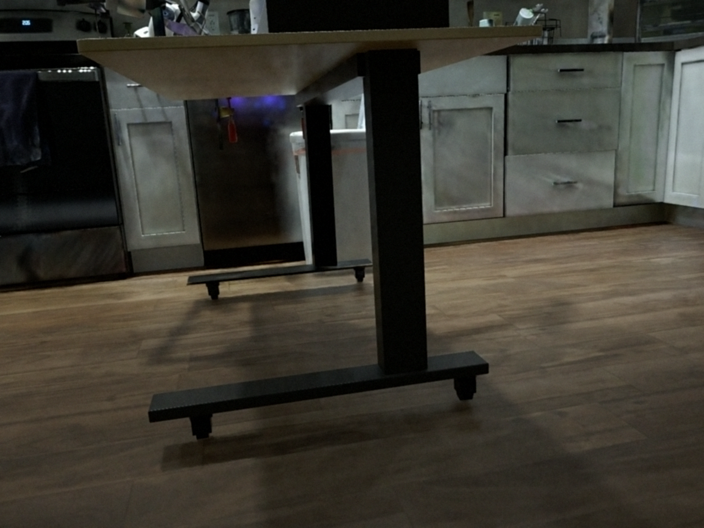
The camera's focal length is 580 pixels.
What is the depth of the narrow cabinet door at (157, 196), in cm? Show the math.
True size ≈ 58.1 cm
Endpoints: (147, 108), (163, 246)
Size in the image = √((163 - 147)² + (246 - 108)²) = 139 px
Depth = focal length × true size / size in the image = 580 × 58.1 / 139 = 242.4 cm
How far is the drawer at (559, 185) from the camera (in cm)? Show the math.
True size ≈ 29.6 cm
Endpoints: (557, 153), (561, 212)
Size in the image = √((561 - 557)² + (212 - 153)²) = 59 px
Depth = focal length × true size / size in the image = 580 × 29.6 / 59 = 291.0 cm
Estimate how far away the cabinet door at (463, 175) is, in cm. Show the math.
True size ≈ 57.9 cm
Endpoints: (462, 95), (464, 219)
Size in the image = √((464 - 462)² + (219 - 95)²) = 124 px
Depth = focal length × true size / size in the image = 580 × 57.9 / 124 = 270.8 cm
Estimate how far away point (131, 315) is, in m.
1.983
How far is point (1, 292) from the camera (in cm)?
238.4
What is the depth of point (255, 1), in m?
1.839
